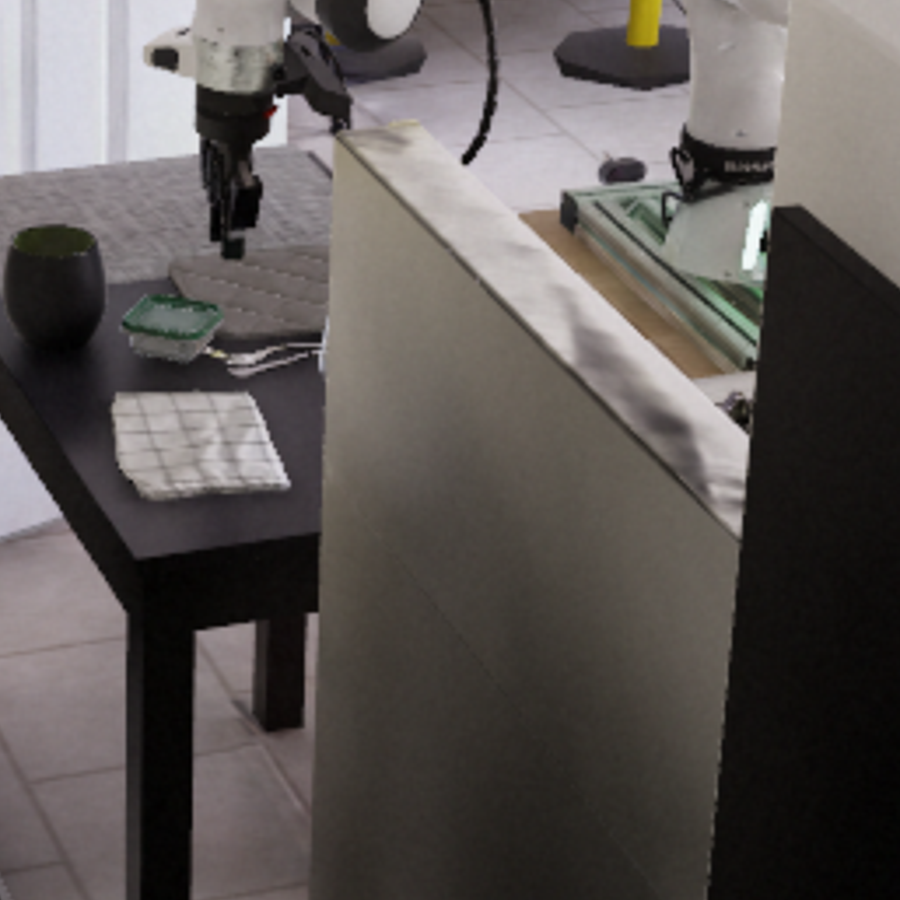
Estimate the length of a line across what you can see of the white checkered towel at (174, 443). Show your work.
Real span ~ 14.9 cm
Edge pixels: (115, 448), (269, 436)
Span in the image = sqrt((269 - 115)**2 + (448 - 436)**2) = 154 px
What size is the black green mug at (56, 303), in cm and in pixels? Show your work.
Real span ~ 13.7 cm
Edge pixels: (56, 224), (56, 353)
Span in the image = 353 - 224 = 129 px
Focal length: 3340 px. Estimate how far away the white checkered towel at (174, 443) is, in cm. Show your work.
Distance from the camera = focal length * real span / span in the image = 3340 * 14.9 / 154 = 323.2 cm
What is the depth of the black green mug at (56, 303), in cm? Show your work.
Distance from the camera = focal length * real span / span in the image = 3340 * 13.7 / 129 = 354.7 cm
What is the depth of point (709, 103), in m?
3.42
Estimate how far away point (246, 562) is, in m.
3.04
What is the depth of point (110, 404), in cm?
325.8
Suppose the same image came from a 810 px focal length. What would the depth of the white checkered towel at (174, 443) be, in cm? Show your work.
Distance from the camera = focal length * real span / span in the image = 810 * 14.9 / 154 = 78.4 cm
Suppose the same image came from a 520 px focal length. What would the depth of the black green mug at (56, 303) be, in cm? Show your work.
Distance from the camera = focal length * real span / span in the image = 520 * 13.7 / 129 = 55.2 cm
